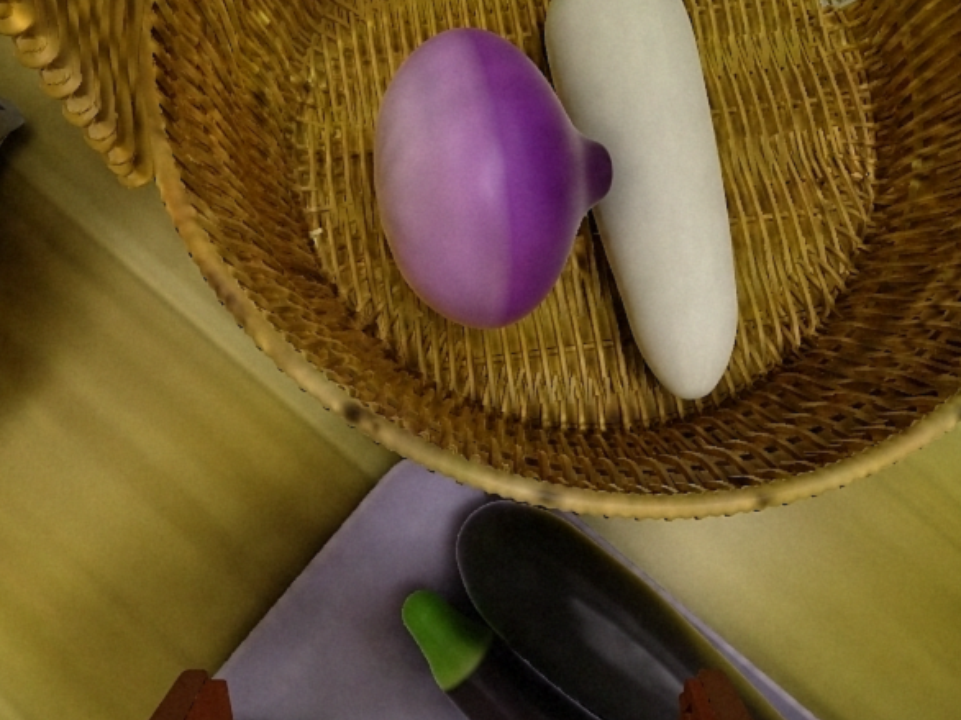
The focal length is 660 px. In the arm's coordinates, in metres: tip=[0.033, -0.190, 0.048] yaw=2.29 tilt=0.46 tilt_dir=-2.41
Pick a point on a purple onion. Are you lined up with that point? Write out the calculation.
Purple onion: at (451, 204)
Going straight down, the gripper lands at: (468, 593)
Gap right in the picture ≈ -0.002 m
Gap up in the picture ≈ 0.099 m
Picture right, in the arm's axes = (cos(yaw), sin(yaw)) = (cos(2.29), sin(2.29)) = (-0.659, 0.752)
Picture up, in the arm's axes = (-sin(yaw), cos(yaw)) = (-0.752, -0.659)
Move = gap right × picture right + gap up × picture up = -0.002 × (-0.659, 0.752) + 0.099 × (-0.752, -0.659) = (-0.073, -0.067) m
New position = tip + move = (0.033, -0.190) + (-0.073, -0.067) = (-0.040, -0.257) m
Length of the move = √((-0.073)² + (-0.067)²) = 0.099 m
Lined up (within 0.02 m)? 0.099 ≥ 0.02, so no
